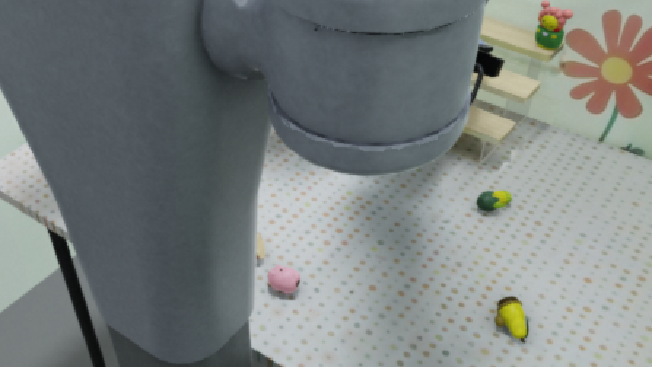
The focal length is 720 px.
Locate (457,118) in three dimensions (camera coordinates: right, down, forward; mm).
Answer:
(70, -34, 397)

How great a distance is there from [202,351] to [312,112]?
34.1 centimetres

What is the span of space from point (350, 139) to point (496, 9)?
86.1 centimetres

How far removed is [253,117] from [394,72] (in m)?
0.163

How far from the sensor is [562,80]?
1.155 meters

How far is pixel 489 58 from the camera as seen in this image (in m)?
1.012

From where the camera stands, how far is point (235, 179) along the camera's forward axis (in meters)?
0.525

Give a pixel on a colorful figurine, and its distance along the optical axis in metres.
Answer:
(550, 26), 1.073 metres

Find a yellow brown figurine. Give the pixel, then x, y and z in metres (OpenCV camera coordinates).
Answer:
(505, 315), at (0.211, 0.157, 0.872)

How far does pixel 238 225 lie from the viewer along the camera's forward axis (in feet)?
1.902

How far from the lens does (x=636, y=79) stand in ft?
3.539

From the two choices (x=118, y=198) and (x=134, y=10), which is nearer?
(x=134, y=10)

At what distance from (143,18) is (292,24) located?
89 mm

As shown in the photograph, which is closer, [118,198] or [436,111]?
[436,111]

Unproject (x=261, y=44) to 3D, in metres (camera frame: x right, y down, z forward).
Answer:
(-0.035, -0.074, 0.388)

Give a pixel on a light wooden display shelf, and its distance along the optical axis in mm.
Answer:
[490, 123], 1100 mm

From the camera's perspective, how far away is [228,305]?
0.631 metres

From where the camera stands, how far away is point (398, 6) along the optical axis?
325 millimetres

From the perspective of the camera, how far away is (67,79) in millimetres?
455

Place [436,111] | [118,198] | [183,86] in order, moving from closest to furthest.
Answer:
[436,111] → [183,86] → [118,198]
